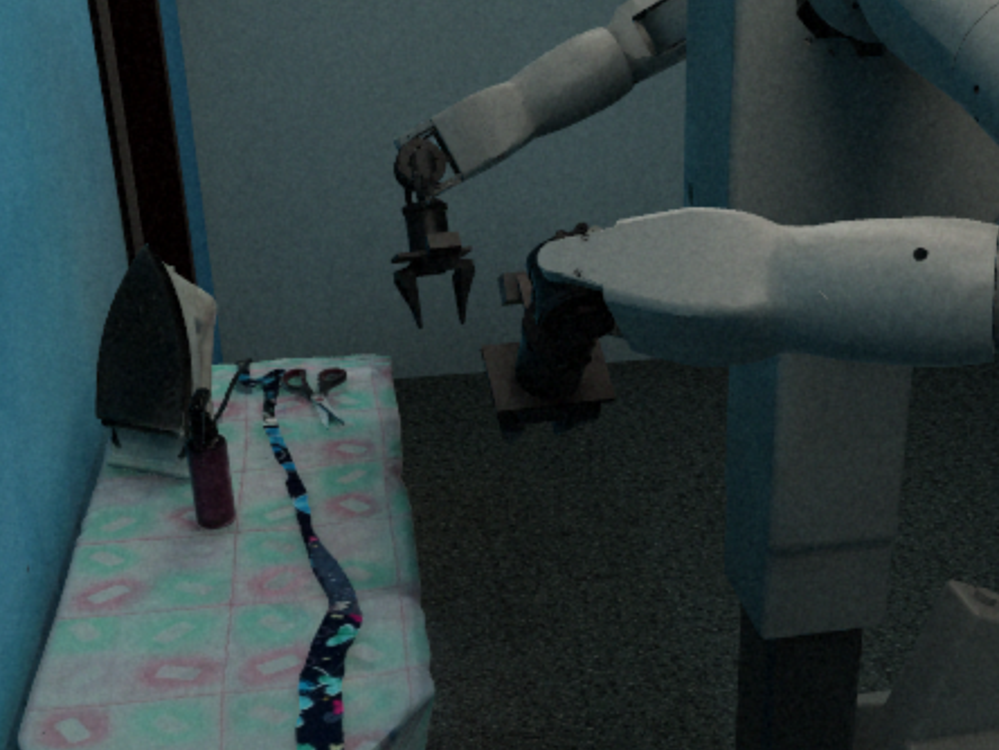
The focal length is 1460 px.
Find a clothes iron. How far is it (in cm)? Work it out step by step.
Position in the image: (147, 316)
Endpoints: (136, 472), (173, 269)
Apparent size = sqrt((173 - 136)^2 + (472 - 269)^2) = 206 px
Real size ≈ 24.7 cm
Distance = focal length * real size / apparent size = 1460 * 24.7 / 206 = 175.1 cm
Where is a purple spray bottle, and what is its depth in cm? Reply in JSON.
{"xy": [219, 503], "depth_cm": 161.2}
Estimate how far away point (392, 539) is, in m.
1.609
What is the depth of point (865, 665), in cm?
287.4
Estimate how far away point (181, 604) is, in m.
1.486
